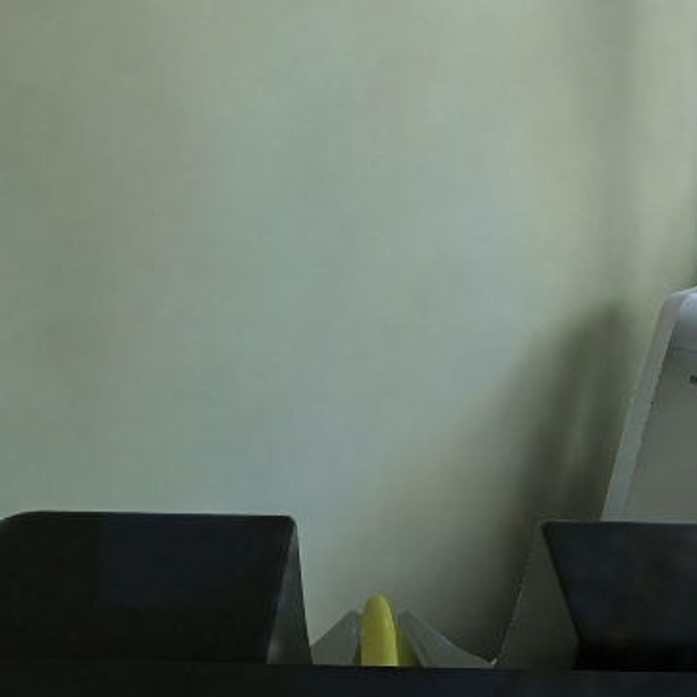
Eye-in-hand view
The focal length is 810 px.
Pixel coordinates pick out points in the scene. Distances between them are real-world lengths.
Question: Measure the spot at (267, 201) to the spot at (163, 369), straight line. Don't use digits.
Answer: eighty-nine millimetres

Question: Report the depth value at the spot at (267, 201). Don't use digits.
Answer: three hundred sixty-nine millimetres

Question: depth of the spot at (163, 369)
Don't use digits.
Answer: three hundred forty-eight millimetres

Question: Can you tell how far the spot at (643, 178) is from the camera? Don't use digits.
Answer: six hundred seventeen millimetres

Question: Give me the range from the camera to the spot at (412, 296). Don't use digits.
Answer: four hundred fifty-two millimetres

